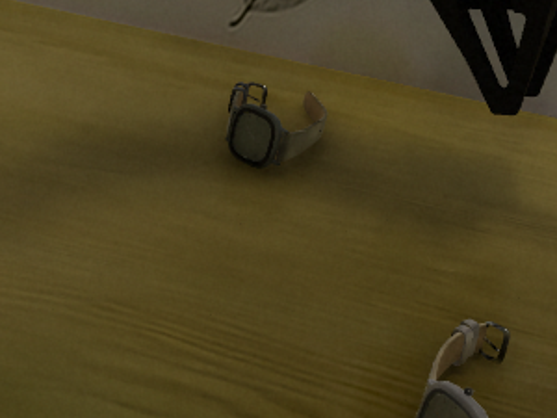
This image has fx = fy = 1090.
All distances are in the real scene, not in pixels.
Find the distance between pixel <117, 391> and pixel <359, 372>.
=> 9.8 centimetres
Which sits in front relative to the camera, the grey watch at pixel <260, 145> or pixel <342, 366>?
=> pixel <342, 366>
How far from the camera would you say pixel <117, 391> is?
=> 43.3 centimetres
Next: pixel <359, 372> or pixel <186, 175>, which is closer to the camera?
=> pixel <359, 372>
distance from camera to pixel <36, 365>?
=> 44.3 centimetres
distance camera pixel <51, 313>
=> 47.5 centimetres
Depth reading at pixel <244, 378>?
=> 44.7 centimetres
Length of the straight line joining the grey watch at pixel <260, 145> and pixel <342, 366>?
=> 18.7 centimetres
